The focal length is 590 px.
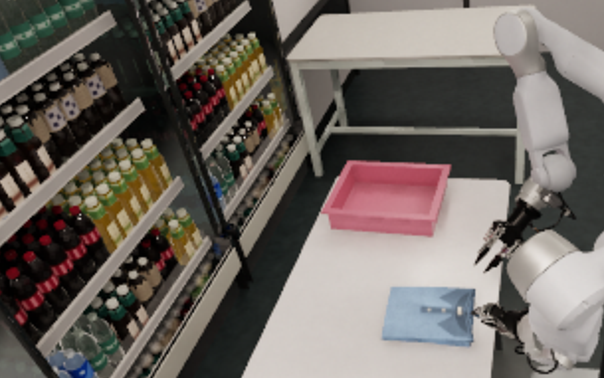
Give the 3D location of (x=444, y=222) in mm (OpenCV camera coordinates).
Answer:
(433, 102, 1754)

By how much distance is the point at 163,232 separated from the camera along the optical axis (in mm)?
2450

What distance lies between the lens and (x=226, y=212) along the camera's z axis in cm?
270.7

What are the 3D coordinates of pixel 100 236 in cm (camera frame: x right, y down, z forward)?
(-66.6, 16.0, 203.0)

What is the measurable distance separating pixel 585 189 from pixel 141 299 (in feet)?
7.108

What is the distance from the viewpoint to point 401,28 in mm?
3085

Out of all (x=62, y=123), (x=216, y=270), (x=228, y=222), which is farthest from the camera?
(x=228, y=222)

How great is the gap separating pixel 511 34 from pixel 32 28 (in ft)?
4.419

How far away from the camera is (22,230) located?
2.000 m

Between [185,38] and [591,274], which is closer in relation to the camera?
[591,274]

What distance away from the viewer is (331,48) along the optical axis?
9.972ft

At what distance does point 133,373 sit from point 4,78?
1.059m

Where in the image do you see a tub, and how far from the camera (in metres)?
(381, 185), 1.968 metres

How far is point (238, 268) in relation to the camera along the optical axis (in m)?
2.650

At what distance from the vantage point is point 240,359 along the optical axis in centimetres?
246.3

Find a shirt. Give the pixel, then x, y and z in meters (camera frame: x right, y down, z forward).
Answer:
[438, 305], at (0.347, 0.297, 1.462)

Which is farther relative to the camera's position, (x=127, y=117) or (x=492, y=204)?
(x=127, y=117)

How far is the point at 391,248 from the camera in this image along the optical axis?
1.710m

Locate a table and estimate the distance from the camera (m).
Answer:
(339, 40), 3.106 m

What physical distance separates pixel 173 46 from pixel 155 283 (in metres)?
0.943
